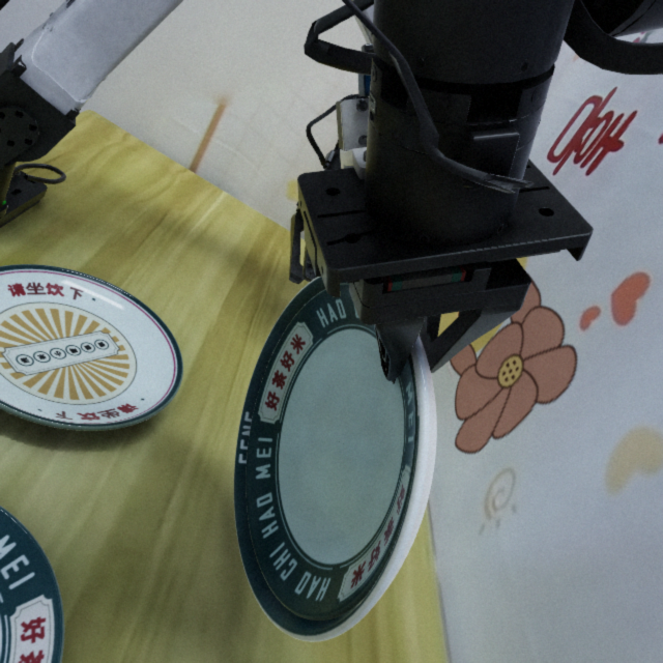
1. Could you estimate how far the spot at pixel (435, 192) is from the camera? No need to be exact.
18 centimetres
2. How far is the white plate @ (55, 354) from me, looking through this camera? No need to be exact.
45 centimetres
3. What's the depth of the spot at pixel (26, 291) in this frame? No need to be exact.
47 centimetres
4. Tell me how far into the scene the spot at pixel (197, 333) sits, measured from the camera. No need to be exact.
59 centimetres
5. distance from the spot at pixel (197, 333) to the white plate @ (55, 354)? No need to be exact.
16 centimetres
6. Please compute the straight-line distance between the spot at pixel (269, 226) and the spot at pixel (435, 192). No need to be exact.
76 centimetres
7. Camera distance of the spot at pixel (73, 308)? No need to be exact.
49 centimetres
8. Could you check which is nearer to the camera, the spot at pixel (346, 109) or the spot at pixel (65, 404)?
the spot at pixel (346, 109)
